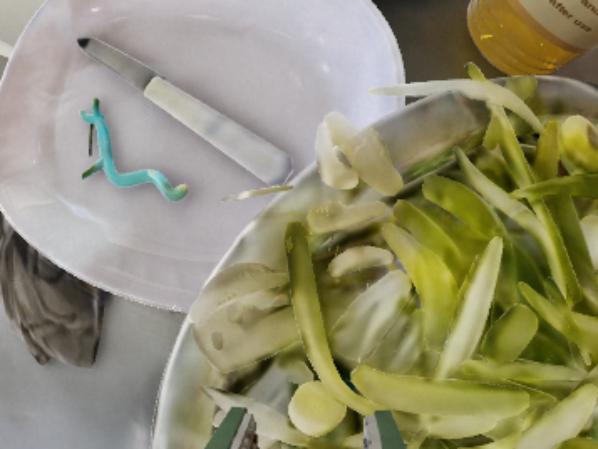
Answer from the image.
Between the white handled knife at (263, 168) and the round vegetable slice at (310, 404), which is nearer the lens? The round vegetable slice is nearer the lens.
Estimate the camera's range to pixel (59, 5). I'd estimate 17.3 centimeters.
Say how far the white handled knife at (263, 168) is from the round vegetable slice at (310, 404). Close to 13.5 centimeters.
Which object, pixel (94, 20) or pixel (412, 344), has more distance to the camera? Pixel (94, 20) is further away.
